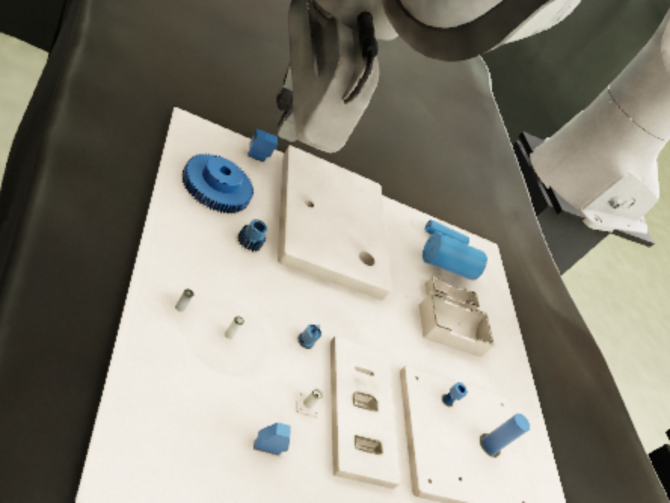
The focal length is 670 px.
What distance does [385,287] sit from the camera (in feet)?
1.943

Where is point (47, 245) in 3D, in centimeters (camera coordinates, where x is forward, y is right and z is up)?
(46.5, -19.7, 0.4)

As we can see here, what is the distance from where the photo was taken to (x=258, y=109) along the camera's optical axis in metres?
0.714

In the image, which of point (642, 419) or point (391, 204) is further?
point (642, 419)

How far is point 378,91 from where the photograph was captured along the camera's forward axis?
2.900ft

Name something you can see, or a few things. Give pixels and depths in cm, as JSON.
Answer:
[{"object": "large blue cylinder", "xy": [447, 248], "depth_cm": 65.4}, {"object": "large blue gear", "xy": [222, 180], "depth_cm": 56.5}]

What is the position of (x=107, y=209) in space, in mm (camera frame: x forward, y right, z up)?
(517, -173, 32)

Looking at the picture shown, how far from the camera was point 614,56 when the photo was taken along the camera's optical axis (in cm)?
181.3

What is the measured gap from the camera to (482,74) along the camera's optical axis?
112.8 centimetres

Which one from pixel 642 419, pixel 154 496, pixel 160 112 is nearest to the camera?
pixel 154 496

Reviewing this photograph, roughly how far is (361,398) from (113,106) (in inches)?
13.12

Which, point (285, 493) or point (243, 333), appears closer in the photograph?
point (285, 493)

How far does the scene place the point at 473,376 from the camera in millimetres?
594

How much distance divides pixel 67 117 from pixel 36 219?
11.7 cm

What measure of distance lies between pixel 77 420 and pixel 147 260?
0.449 feet

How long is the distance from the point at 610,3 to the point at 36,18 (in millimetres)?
1442

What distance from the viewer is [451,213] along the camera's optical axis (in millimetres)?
777

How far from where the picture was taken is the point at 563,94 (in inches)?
74.33
